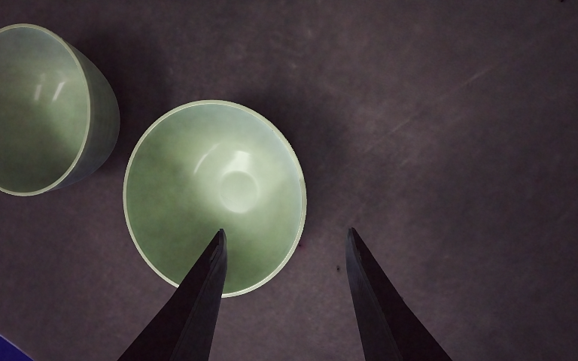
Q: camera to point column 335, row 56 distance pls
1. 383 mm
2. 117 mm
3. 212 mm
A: 3. 212 mm
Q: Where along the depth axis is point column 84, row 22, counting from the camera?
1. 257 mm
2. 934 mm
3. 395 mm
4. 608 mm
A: 1. 257 mm
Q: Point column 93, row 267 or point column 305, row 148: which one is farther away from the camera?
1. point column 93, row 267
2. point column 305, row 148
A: 1. point column 93, row 267
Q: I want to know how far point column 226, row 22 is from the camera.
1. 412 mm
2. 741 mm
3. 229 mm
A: 3. 229 mm
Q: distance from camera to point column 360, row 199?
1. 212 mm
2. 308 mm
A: 1. 212 mm
